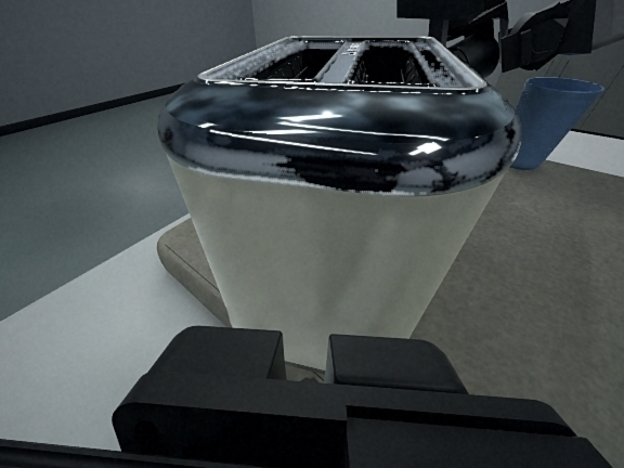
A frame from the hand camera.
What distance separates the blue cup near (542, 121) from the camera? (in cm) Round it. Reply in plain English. Measured from the camera, the blue cup near (542, 121) is 36 cm away.
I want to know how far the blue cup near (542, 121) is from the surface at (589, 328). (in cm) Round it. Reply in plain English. Straight-line distance, the blue cup near (542, 121) to the surface at (589, 328): 28 cm.
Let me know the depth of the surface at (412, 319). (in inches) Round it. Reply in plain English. The surface at (412, 319) lies at roughly 6 in from the camera.
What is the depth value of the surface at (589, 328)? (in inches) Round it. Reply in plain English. The camera is separated from the surface at (589, 328) by 9 in.
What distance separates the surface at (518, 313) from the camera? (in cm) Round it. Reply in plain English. In this image, the depth of the surface at (518, 313) is roughly 23 cm.
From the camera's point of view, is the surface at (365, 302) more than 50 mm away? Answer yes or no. yes
